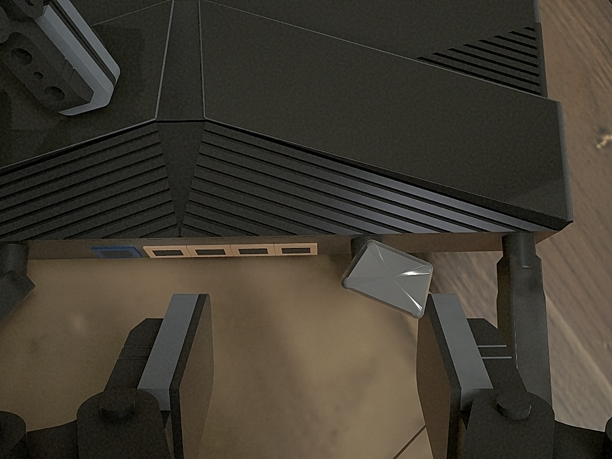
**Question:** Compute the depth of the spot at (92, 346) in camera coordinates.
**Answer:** Approximately 30.7 centimeters.

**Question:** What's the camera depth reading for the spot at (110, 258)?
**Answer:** I'd estimate 30.8 centimeters.

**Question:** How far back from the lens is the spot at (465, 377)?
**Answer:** 13.7 centimeters or so.

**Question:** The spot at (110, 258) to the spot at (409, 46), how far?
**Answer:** About 13.2 centimeters.

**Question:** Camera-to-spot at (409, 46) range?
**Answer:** 30.8 centimeters or so.

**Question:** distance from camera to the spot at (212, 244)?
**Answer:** Its depth is about 29.4 centimeters.

